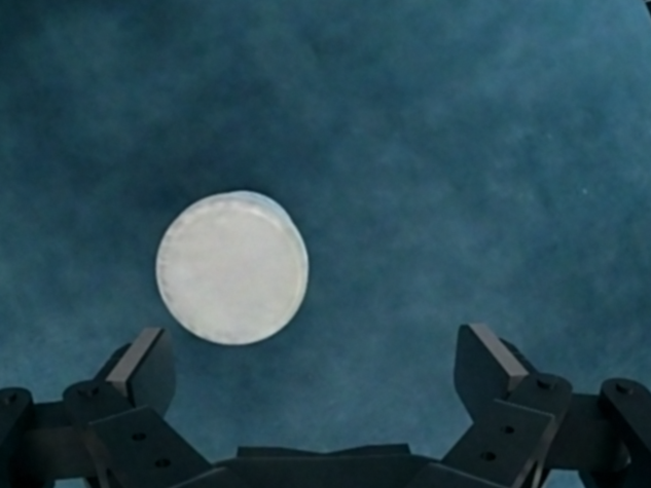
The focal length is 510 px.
Question: What lateral and vertical jog brings the TCP onto the line toward the point at (244, 225)? Answer in meters.
Answer: 0.024 m left and 0.033 m up in the end effector's frame.

Question: remaining TCP advance to the point at (244, 225)? Answer in meters.
Answer: Approximately 0.027 m.

